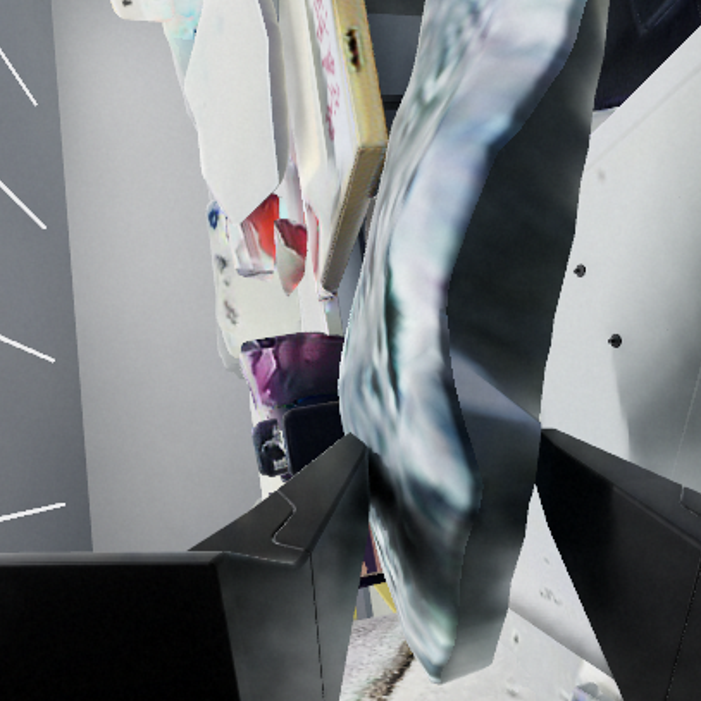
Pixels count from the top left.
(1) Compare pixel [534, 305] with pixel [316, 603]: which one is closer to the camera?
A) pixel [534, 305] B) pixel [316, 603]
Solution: B
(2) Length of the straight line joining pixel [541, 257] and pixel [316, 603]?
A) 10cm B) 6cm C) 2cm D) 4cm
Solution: B
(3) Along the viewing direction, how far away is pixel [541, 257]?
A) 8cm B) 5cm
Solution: A
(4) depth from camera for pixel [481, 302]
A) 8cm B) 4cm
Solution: A
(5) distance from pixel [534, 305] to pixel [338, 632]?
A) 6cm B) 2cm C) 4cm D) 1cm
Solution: A
